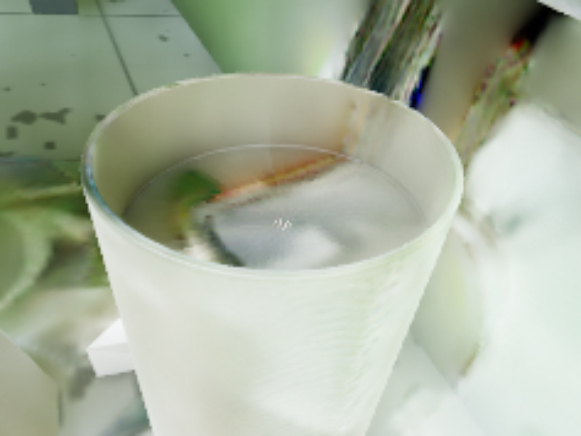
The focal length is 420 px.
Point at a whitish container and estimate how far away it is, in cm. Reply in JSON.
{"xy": [199, 214], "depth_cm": 11.3}
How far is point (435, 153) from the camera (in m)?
0.118
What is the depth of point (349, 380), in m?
0.101
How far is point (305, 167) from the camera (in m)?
0.137
